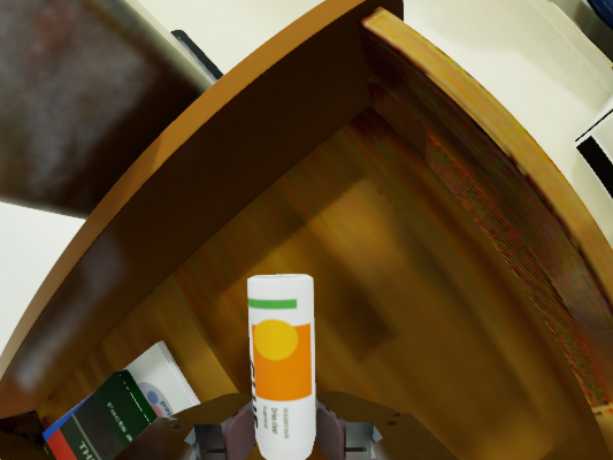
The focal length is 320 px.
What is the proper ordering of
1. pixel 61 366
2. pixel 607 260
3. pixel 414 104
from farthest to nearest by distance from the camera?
1. pixel 61 366
2. pixel 414 104
3. pixel 607 260

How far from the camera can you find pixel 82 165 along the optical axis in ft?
0.45

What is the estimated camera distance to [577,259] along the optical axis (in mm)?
98

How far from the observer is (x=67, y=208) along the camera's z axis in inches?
5.94

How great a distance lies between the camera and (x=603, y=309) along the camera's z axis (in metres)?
0.09

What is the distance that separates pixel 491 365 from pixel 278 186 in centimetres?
19.3

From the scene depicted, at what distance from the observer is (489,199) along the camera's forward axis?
150mm

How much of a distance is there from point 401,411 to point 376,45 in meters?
0.22

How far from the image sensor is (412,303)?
193 millimetres

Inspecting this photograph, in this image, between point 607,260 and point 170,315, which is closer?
point 607,260

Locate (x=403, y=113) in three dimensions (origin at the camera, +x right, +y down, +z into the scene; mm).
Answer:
(58, -70, 176)

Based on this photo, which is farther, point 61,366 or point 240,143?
point 61,366

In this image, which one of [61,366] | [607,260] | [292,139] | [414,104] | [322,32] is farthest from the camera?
[61,366]

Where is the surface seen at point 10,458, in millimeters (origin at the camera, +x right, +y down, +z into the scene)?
(-362, 282, 194)

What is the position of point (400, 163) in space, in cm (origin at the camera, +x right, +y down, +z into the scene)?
(6.4, -4.5, 20.7)

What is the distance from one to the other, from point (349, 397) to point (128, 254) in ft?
0.53

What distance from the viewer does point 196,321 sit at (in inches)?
8.99

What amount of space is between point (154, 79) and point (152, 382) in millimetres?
221

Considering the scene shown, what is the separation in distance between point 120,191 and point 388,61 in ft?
0.49

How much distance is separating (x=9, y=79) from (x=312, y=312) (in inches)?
7.19

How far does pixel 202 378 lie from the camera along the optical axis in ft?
0.72

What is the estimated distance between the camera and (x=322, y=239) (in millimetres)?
213
